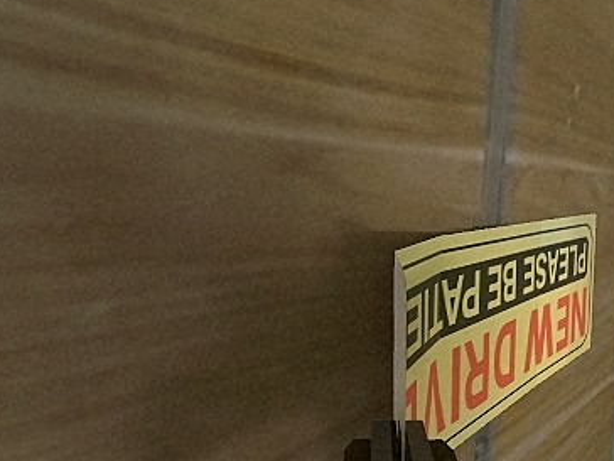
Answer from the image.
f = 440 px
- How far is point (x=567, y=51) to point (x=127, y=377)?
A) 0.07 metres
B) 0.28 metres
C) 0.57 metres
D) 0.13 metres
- B
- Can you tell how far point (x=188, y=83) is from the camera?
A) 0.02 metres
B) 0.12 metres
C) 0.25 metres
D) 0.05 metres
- B
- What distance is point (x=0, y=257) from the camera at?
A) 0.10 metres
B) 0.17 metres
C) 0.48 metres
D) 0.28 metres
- A
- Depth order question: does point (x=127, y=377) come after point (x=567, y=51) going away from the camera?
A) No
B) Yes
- A
